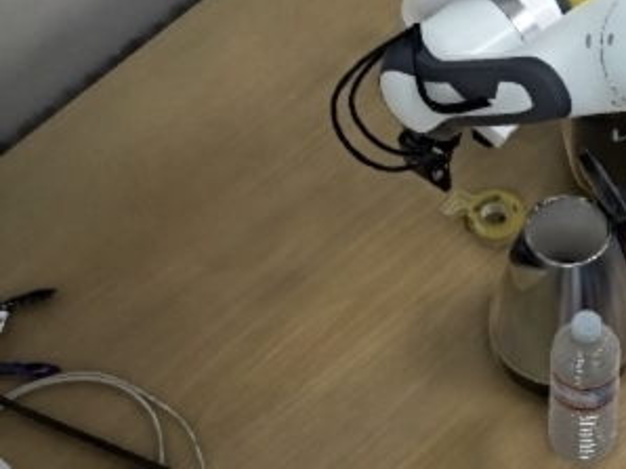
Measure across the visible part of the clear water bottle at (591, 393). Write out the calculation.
True span ≈ 6.1 cm
Endpoints: (550, 392), (617, 395)
Span in the image = sqrt((617 - 550)^2 + (395 - 392)^2) = 67 px
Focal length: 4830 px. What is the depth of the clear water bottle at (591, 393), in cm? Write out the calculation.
Distance = focal length * true span / span in the image = 4830 * 6.1 / 67 = 439.7 cm
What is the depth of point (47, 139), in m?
4.671
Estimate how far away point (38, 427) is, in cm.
446.7
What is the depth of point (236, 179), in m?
4.650
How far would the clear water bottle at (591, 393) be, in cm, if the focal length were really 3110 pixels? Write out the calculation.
Distance = focal length * true span / span in the image = 3110 * 6.1 / 67 = 283.1 cm
